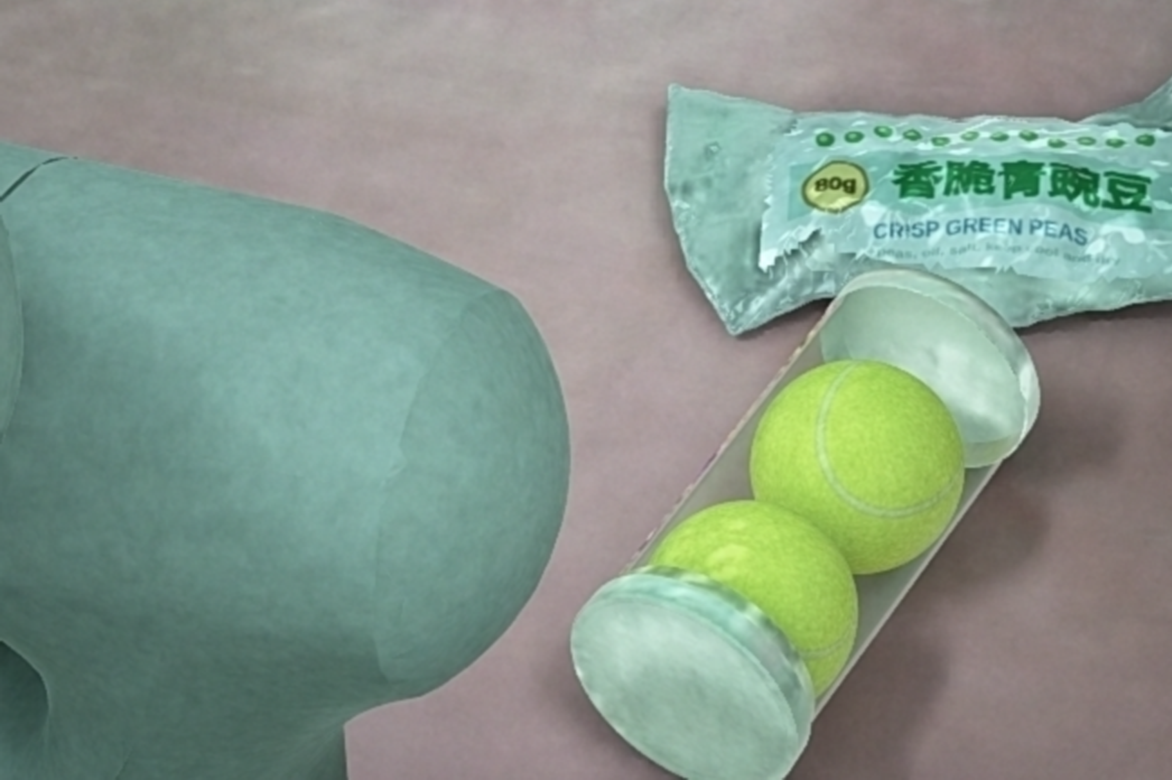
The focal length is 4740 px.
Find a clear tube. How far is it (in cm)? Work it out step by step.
Pixel: (838, 423)
Endpoints: (753, 403), (942, 544)
Apparent span = √((942 - 753)² + (544 - 403)²) = 236 px
Actual span ≈ 7.2 cm
Depth = focal length · actual span / apparent span = 4740 · 7.2 / 236 = 144.6 cm
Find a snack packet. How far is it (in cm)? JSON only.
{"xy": [1088, 192], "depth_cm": 155.2}
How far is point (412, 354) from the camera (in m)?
1.020
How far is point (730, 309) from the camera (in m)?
1.560
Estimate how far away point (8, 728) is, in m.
1.133
